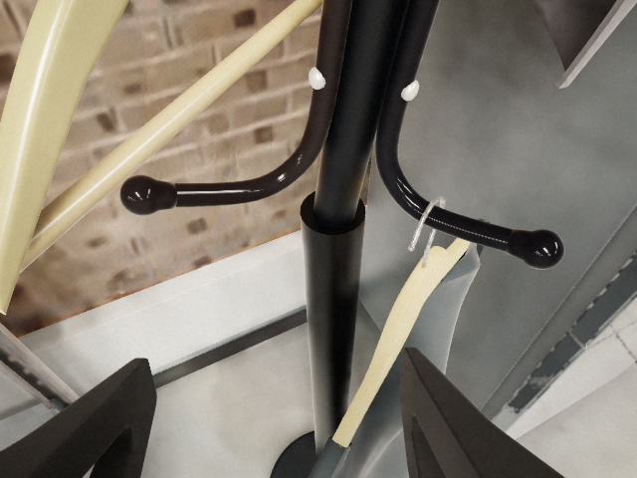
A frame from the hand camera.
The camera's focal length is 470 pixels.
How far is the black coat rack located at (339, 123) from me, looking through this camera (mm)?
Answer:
277
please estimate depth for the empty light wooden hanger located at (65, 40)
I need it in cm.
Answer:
12.7
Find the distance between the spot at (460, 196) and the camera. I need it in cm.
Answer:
77.1
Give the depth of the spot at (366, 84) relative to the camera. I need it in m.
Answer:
0.253
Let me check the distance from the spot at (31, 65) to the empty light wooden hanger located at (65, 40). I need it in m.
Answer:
0.011
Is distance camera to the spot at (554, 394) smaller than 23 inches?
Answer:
No
